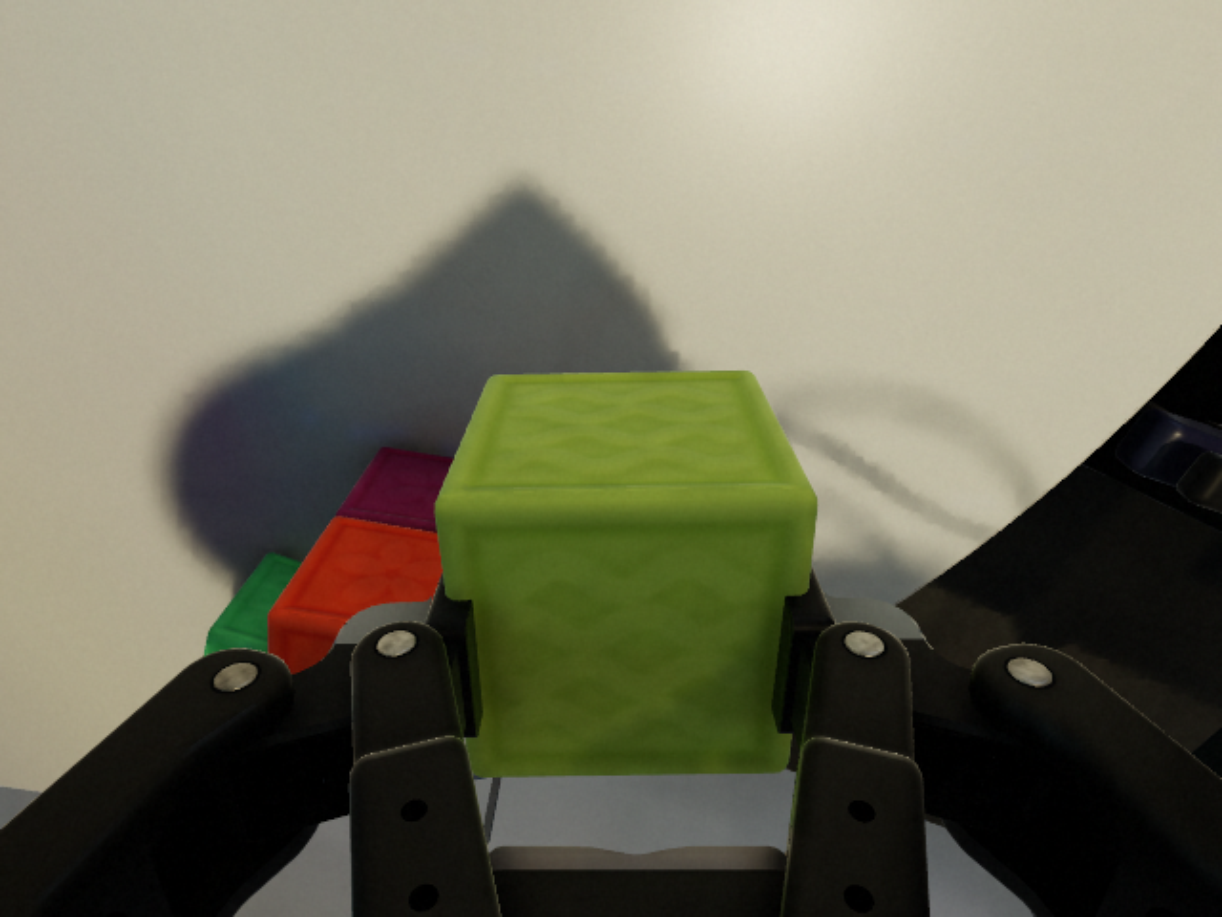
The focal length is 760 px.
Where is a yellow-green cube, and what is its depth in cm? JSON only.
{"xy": [631, 505], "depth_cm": 10.5}
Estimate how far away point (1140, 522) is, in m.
1.136
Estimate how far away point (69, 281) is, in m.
0.277
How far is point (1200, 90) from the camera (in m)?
0.242
